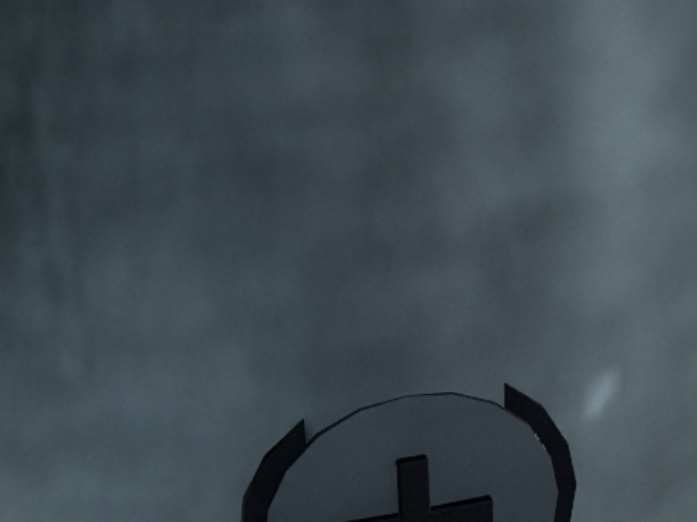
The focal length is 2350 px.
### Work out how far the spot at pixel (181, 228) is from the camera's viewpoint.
About 10.7 centimeters.

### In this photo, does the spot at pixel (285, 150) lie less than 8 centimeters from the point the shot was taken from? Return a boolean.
False

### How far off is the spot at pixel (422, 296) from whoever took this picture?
About 11.0 centimeters.

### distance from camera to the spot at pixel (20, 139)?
About 10.6 centimeters.

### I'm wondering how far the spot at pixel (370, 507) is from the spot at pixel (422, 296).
About 1.2 centimeters.

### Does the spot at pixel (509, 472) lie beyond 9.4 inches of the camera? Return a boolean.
False

